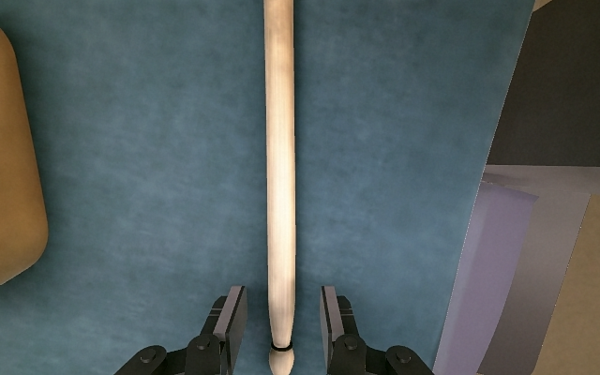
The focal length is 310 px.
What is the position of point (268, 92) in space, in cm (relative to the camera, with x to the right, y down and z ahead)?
(-1.6, -4.9, 15.7)

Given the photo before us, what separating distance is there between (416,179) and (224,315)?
0.122m

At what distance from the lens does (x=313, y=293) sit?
179 millimetres

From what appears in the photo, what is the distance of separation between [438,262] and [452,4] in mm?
142

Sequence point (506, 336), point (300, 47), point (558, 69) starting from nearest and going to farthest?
point (300, 47) → point (558, 69) → point (506, 336)

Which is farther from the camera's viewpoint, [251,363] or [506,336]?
[506,336]

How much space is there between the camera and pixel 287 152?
15.9 centimetres

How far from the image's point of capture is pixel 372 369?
0.113m

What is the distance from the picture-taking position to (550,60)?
0.789ft

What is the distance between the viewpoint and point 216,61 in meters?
0.169

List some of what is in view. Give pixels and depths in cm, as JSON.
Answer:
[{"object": "wooden drumstick", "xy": [278, 257], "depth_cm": 16.3}]

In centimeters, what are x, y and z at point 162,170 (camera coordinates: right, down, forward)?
(-7.8, -1.0, 17.4)

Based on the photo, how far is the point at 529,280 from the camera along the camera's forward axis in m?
0.747

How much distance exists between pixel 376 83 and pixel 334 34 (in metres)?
0.035

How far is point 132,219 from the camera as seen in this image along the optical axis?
0.581 ft

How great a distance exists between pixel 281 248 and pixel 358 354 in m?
0.065

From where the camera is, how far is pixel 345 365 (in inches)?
4.30

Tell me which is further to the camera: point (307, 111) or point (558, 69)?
point (558, 69)
